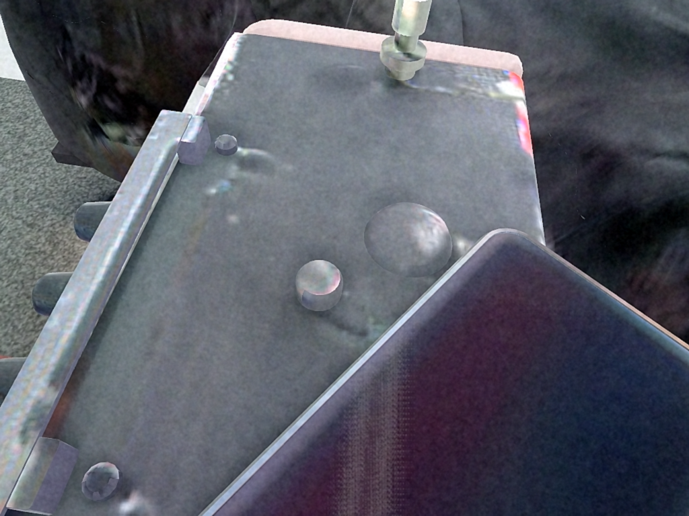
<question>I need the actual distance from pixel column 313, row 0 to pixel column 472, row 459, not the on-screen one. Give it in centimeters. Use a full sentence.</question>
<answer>A straight line from pixel column 313, row 0 to pixel column 472, row 459 would be 52.1 centimetres long.</answer>
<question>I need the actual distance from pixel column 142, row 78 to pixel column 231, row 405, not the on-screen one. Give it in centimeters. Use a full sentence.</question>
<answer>A straight line from pixel column 142, row 78 to pixel column 231, row 405 would be 68.2 centimetres long.</answer>
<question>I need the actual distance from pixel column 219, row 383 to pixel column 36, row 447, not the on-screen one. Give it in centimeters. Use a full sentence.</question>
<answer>A straight line from pixel column 219, row 383 to pixel column 36, row 447 would be 3.7 centimetres long.</answer>
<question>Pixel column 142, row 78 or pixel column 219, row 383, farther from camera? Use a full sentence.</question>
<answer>Ranking pixel column 142, row 78 and pixel column 219, row 383 by depth, the farther comes out as pixel column 142, row 78.</answer>
